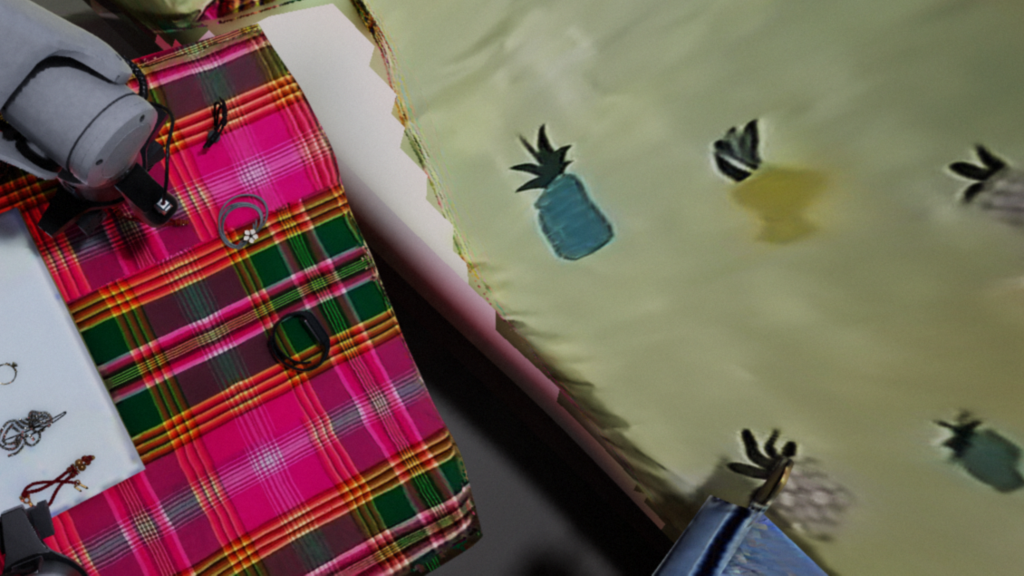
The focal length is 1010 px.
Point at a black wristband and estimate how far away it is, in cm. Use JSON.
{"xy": [308, 324], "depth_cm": 107.6}
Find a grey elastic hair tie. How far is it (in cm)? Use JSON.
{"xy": [251, 238], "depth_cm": 106.6}
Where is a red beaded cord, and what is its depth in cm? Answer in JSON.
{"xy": [83, 459], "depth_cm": 96.7}
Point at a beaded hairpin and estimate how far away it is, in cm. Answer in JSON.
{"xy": [15, 441], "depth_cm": 94.7}
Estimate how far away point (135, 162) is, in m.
0.847
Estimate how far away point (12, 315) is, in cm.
95.7
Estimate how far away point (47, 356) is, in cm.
96.6
